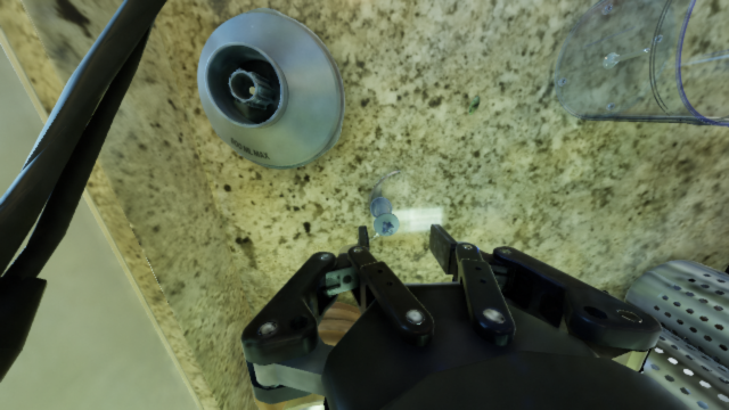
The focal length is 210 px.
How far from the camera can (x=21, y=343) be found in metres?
0.039

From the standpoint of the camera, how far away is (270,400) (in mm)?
70

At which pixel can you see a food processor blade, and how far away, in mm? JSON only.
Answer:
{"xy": [382, 216], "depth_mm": 219}

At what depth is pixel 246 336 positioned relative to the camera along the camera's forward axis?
0.067 metres

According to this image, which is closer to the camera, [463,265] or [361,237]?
[463,265]

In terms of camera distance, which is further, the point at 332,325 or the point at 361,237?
the point at 332,325

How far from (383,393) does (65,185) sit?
89 millimetres

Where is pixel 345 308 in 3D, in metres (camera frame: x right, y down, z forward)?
(-0.028, 0.154, 0.315)

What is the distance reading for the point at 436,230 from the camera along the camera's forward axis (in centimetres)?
15.2

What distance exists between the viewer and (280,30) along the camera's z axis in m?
0.170

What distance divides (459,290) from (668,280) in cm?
44.9

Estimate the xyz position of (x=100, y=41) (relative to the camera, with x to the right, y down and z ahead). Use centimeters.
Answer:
(-5.8, -3.6, 4.6)

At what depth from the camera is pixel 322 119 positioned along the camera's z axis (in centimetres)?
19.4

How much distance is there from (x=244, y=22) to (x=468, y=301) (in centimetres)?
24.4

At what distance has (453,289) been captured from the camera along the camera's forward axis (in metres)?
0.090

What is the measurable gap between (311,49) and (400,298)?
203mm

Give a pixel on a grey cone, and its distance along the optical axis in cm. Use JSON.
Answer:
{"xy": [268, 115], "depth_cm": 18.3}

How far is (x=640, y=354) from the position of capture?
69 mm

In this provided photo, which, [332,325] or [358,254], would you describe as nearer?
[358,254]
